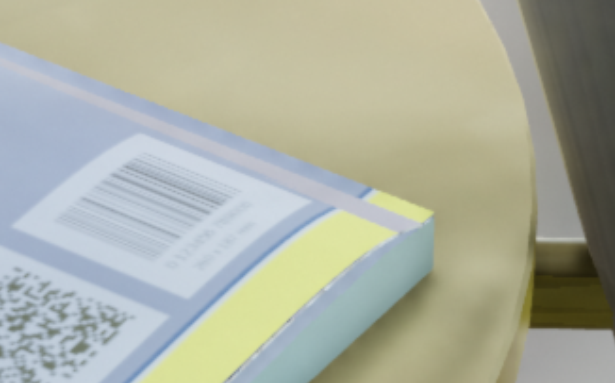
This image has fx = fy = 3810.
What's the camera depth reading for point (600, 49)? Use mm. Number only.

614

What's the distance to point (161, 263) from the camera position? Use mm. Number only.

604

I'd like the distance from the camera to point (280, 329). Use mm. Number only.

591

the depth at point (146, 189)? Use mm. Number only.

620

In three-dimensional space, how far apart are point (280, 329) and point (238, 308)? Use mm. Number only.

8

